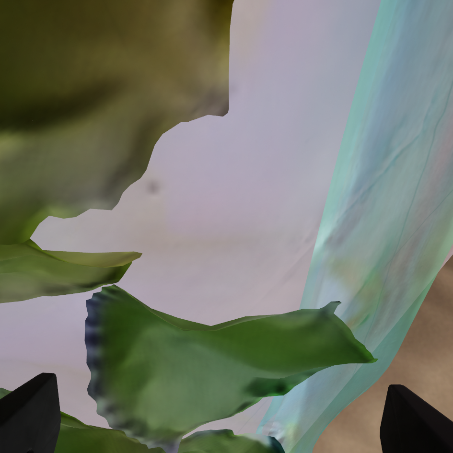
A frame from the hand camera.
Where does the broad green leaf seen at 156,382 sit laterally compared with the fingertips? [cm]
Answer: 1.6 cm left
how far to pixel 279,449 from the fingertips
[cm]
Answer: 5.7 cm
vertical offset of pixel 104,302 from the tool axis in the end effector's frame? [cm]
Answer: 2.2 cm up
gripper has to go left to reach pixel 104,302? Write 1 for yes and 0 for no.
Answer: 1
Depth to pixel 216,382, please. [cm]
Answer: 12.5 cm
